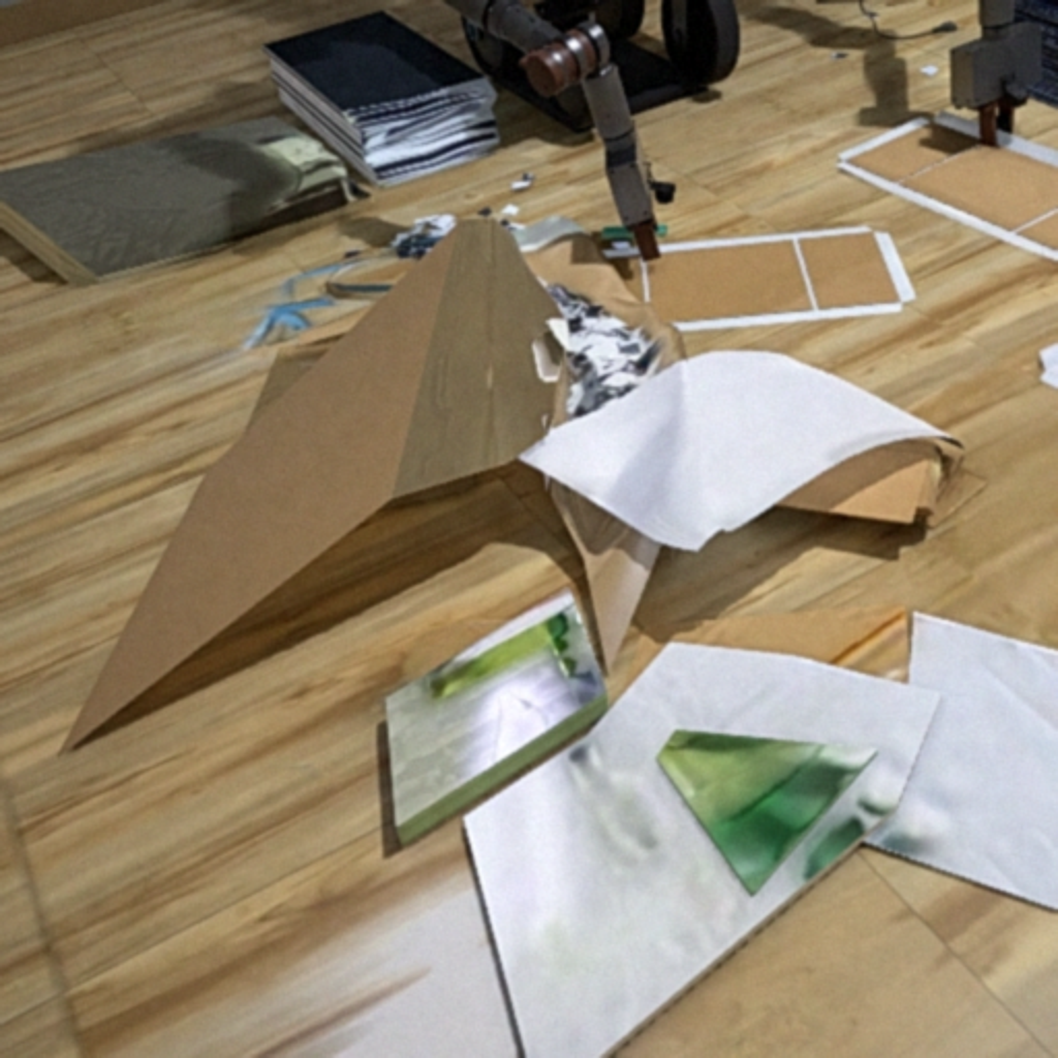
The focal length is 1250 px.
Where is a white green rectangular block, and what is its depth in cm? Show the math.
Location: (563, 685)
Edges: (390, 774), (590, 644)
Size in the image = √((590 − 390)² + (774 − 644)²) = 239 px
Physical size ≈ 22.5 cm
Distance = focal length × physical size / size in the image = 1250 × 22.5 / 239 = 117.7 cm
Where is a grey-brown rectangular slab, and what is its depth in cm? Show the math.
Location: (263, 168)
Edges: (11, 235), (347, 167)
Size in the image = √((347 − 11)² + (235 − 167)²) = 343 px
Physical size ≈ 56.4 cm
Distance = focal length × physical size / size in the image = 1250 × 56.4 / 343 = 205.5 cm
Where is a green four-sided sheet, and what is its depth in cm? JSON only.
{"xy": [763, 788], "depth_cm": 105.2}
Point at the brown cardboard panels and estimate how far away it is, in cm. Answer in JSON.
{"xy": [974, 197], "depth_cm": 180.7}
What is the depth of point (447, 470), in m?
1.258
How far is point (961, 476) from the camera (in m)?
1.345
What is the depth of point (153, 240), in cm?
193.2
